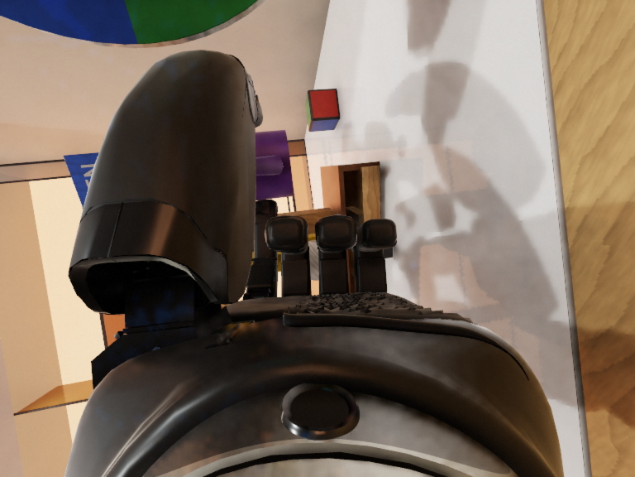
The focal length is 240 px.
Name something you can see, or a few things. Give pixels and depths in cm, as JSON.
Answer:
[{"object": "cube", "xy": [326, 110], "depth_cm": 28.9}]

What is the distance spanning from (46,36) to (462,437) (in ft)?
1.55

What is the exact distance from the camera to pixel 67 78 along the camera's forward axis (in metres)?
0.34

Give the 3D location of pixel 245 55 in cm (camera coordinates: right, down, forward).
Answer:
(-10.1, -25.5, 33.6)

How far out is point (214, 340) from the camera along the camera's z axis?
0.114ft

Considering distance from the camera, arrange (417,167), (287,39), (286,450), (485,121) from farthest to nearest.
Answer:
(287,39) > (417,167) > (485,121) > (286,450)

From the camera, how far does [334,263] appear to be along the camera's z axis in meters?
0.13

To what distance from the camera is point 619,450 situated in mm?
67

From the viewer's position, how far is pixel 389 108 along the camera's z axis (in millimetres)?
171

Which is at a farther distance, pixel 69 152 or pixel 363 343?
pixel 69 152

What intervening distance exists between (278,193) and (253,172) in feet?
0.25

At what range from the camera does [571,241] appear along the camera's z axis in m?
0.07

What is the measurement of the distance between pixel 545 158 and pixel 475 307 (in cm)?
7.0

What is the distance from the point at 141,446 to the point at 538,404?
4.9cm

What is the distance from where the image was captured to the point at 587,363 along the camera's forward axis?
7.2 cm

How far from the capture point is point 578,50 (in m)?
0.07

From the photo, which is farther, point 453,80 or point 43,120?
point 43,120

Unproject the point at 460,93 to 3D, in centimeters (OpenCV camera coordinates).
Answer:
(6.3, -6.4, 10.6)
